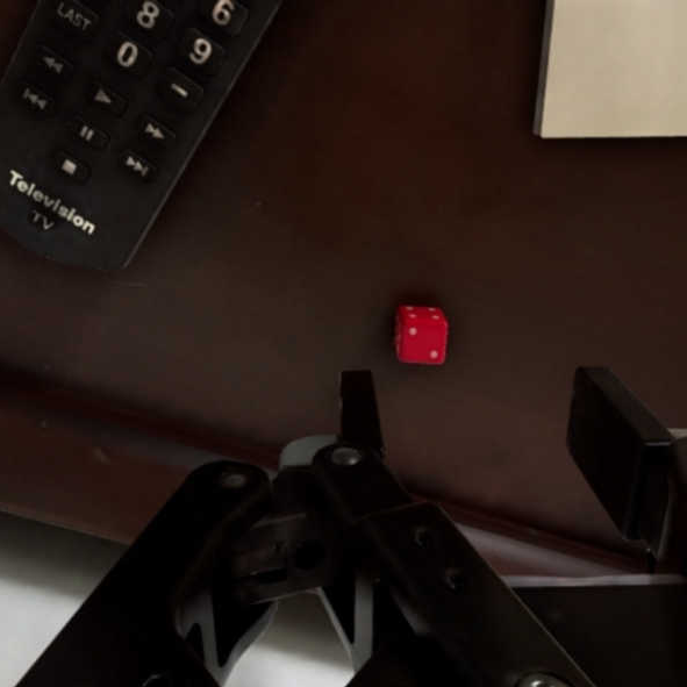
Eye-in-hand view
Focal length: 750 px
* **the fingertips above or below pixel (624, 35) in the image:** Below.
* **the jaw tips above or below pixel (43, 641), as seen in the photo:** Above.
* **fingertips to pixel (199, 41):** 4 in.
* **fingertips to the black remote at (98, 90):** 5 in.
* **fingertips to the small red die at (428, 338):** 2 in.
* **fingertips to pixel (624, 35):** 4 in.
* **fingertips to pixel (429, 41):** 4 in.
